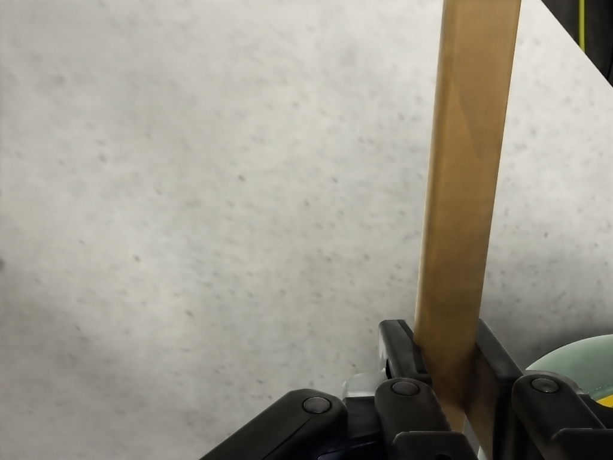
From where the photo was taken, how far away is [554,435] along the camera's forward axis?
0.105 meters

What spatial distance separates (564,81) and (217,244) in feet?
0.590

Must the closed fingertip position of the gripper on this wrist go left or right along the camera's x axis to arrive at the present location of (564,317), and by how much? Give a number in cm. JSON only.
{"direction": "right", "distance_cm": 10.3}

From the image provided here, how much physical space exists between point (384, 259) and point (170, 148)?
119mm

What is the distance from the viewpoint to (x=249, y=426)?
0.109 metres

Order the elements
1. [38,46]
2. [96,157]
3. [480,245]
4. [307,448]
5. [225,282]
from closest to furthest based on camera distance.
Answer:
[307,448], [480,245], [38,46], [96,157], [225,282]

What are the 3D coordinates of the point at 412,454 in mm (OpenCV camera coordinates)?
(16, 34, 93)

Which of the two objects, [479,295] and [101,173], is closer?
[479,295]

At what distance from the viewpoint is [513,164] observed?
0.292 meters

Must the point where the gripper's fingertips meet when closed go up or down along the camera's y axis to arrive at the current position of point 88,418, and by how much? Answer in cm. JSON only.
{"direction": "down", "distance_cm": 7.7}

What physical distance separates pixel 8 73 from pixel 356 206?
17.1 cm

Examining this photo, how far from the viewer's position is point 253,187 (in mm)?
298

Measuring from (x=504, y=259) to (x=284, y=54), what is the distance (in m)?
0.149

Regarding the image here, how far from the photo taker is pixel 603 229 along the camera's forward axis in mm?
305

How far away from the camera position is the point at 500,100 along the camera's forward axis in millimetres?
116

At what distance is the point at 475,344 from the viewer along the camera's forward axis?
5.88 inches

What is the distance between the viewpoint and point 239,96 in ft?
0.919

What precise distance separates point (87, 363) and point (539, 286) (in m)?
0.246

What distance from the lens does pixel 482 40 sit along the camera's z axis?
0.359ft

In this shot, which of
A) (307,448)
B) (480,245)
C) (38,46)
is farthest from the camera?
(38,46)

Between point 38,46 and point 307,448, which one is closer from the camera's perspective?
point 307,448

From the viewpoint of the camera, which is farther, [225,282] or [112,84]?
[225,282]

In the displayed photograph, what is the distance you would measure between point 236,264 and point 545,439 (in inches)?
8.79

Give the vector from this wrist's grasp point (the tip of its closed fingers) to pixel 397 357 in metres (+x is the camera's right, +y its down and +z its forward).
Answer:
(-0.012, -0.003, -0.026)

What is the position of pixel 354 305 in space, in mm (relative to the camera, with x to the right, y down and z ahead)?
(25, 40, 324)

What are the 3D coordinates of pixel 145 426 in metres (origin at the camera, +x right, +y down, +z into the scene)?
(-0.094, 0.114, 0.359)

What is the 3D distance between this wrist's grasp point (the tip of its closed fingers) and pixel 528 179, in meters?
0.157
